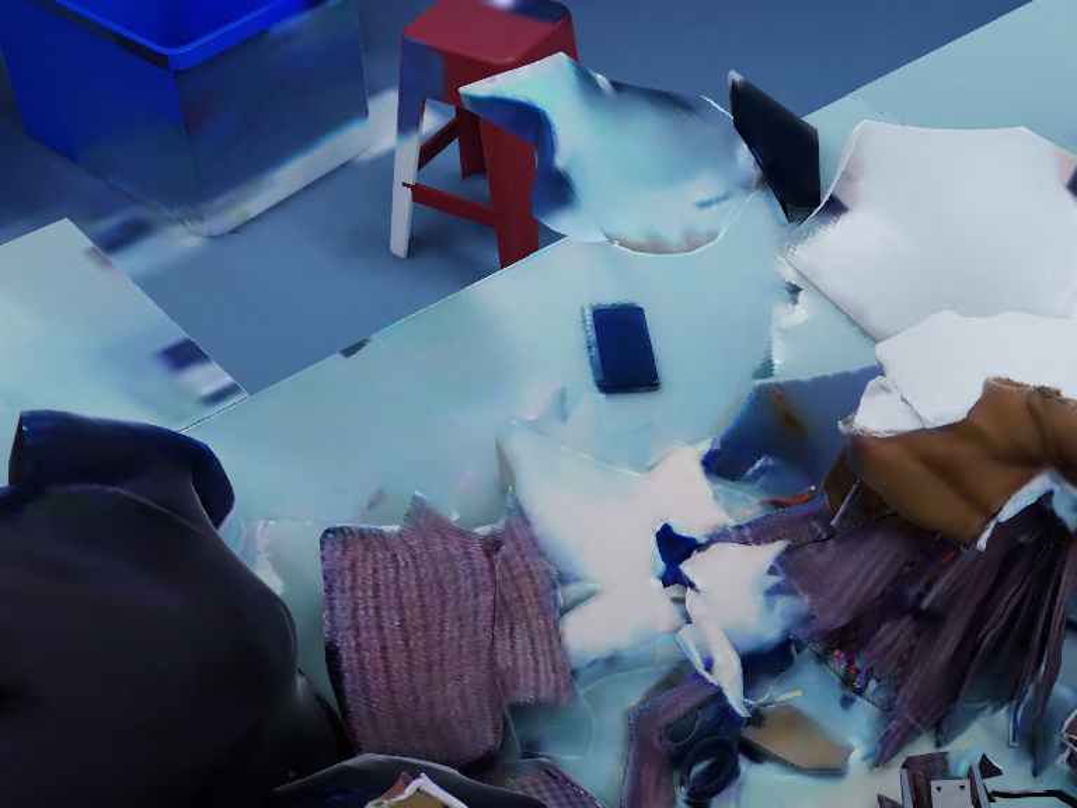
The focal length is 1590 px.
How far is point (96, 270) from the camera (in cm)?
206.0
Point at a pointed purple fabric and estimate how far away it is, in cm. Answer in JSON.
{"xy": [957, 619], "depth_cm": 149.1}
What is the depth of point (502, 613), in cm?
152.2
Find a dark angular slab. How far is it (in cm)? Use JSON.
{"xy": [794, 150], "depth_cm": 218.2}
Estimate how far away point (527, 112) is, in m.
2.241
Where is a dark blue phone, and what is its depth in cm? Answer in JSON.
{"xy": [623, 335], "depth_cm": 191.2}
